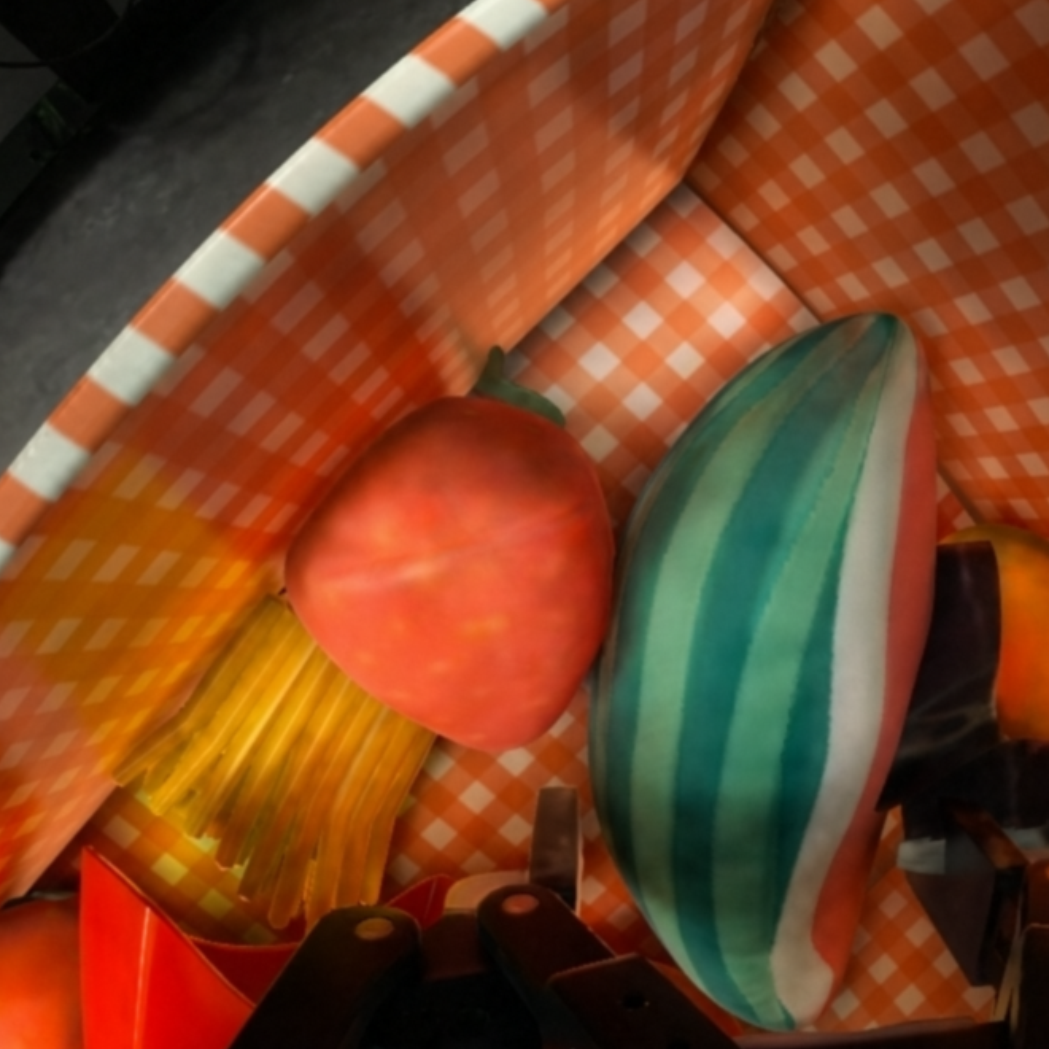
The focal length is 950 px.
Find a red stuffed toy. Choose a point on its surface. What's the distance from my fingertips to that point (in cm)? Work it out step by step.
Where the fingertips would meet: pixel (743, 821), depth: about 16.9 cm
Red stuffed toy: pixel (415, 542), depth: about 11.9 cm
Ahead = object depth - fingertip depth = 11.9 - 16.9 = -5.0 cm
Right of the fingertips: about -5.3 cm
Down from the fingertips: about -4.5 cm
Distance = sqrt(ahead^2 + right^2 + down^2) = sqrt((-5.0)^2 + (-5.3)^2 + (-4.5)^2) = 8.6 cm
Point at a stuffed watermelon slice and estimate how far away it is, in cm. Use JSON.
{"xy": [790, 456], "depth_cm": 11.9}
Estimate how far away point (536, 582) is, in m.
0.122
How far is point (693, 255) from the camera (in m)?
0.159
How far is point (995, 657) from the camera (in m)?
0.142
